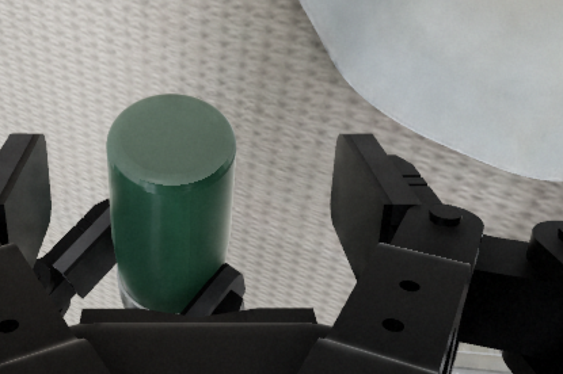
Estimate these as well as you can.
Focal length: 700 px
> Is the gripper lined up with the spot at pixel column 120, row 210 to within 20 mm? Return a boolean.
False
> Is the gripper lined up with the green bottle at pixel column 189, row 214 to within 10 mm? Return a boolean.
False
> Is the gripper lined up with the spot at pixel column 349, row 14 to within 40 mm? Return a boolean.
False
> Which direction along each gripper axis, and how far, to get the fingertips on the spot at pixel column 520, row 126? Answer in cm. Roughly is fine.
right by 14, then down by 4, then forward by 13
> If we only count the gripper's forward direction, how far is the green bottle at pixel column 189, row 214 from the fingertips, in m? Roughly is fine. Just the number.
0.03
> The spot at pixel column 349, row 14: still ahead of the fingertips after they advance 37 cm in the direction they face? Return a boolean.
False
